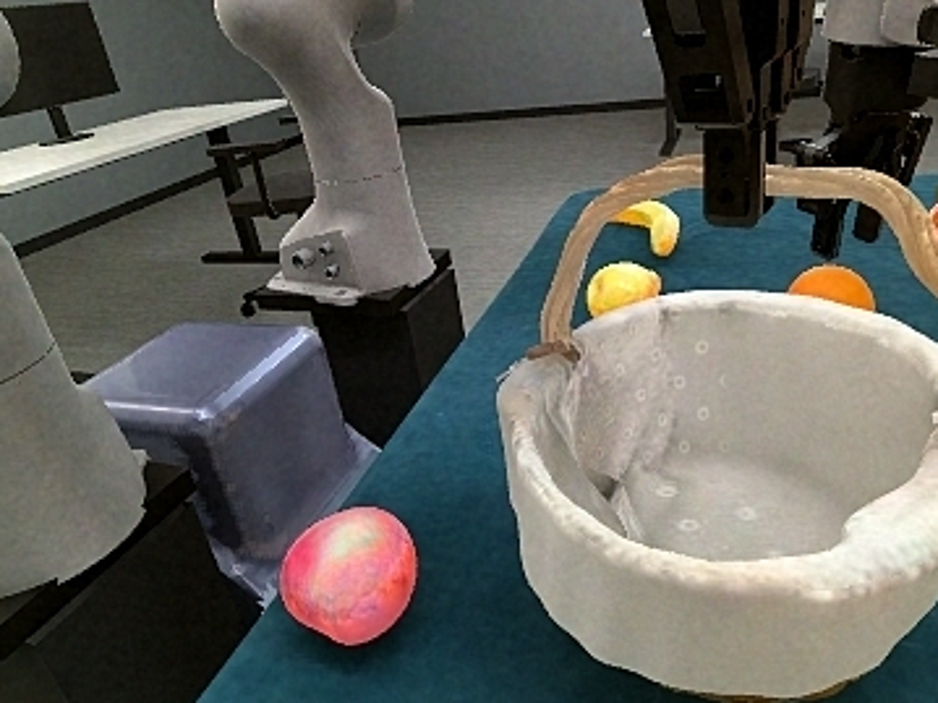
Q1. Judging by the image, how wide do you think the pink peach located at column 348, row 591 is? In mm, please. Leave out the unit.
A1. 72

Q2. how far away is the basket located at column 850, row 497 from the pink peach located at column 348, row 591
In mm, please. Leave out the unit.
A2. 278

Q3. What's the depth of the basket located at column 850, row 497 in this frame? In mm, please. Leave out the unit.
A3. 388

